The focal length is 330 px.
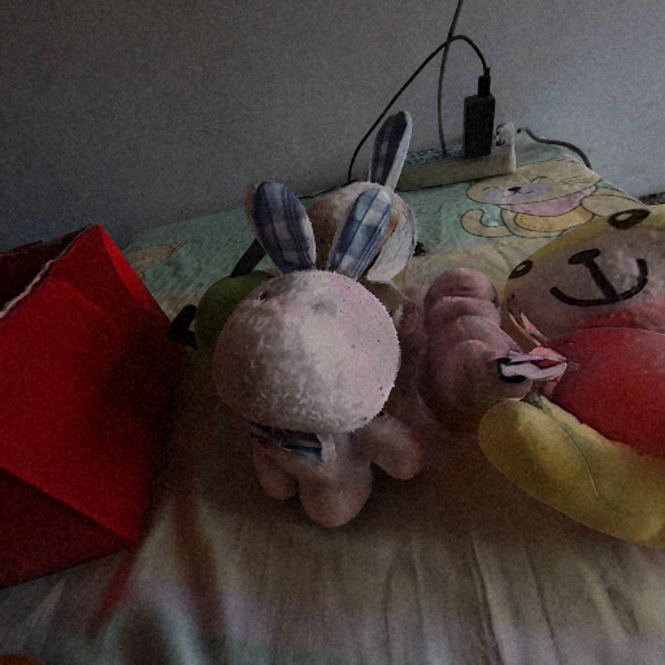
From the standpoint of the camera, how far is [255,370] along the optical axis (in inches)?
4.38

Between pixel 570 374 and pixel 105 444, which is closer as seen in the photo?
pixel 570 374

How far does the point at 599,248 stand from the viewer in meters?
0.157

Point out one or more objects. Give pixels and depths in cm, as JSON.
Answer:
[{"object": "black charger", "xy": [473, 135], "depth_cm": 40.1}, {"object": "power strip", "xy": [414, 170], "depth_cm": 45.9}]

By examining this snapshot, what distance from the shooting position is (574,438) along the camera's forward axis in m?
0.110

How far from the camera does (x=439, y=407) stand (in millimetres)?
147

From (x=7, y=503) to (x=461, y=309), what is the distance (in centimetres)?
22.0

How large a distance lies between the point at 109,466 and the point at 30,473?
0.142ft

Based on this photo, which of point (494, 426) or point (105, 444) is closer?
point (494, 426)

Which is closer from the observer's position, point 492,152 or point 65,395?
point 65,395

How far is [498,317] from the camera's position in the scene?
174 mm

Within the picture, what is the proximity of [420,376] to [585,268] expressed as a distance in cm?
9.3

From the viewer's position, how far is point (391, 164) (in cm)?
20.0

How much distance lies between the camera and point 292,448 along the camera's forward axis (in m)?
0.136

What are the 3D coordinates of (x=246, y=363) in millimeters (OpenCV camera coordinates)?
(-30, 10, 113)

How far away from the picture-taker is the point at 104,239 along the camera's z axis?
23.8 centimetres

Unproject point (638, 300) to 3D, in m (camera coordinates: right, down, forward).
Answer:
(0.127, -0.013, 0.136)

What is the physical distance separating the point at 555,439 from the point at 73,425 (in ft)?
0.676
